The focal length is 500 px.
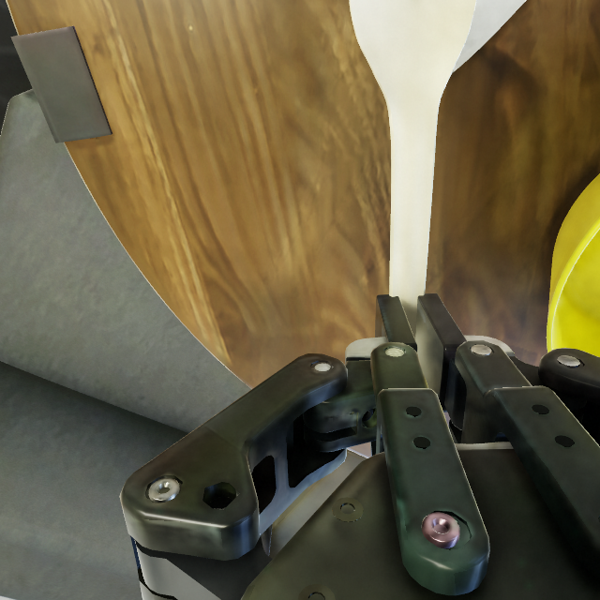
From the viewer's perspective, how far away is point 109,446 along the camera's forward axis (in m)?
1.185

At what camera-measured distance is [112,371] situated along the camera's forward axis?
1.205 m

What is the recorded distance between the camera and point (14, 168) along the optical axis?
37.12 inches

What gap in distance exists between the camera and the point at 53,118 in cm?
23.8

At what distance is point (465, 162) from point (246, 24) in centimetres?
12.4

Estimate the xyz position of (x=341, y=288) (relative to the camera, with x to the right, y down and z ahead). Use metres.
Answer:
(0.025, -0.007, 0.297)

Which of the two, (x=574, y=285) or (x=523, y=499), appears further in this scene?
(x=574, y=285)

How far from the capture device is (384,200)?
26.6 centimetres

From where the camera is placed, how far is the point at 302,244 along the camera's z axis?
28.0 centimetres

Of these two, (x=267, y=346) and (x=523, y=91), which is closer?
(x=523, y=91)

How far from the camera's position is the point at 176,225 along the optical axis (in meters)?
0.273

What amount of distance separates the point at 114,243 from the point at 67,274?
13.7cm

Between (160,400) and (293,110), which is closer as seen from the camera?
(293,110)

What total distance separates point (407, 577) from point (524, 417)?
0.038 m

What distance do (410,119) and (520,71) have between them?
0.122 meters

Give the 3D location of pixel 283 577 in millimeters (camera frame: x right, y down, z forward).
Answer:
(-2, 39, 71)

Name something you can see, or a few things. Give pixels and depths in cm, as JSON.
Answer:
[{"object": "cream spoon", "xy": [419, 67], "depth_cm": 14.6}]

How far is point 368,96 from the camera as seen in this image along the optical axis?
0.236m
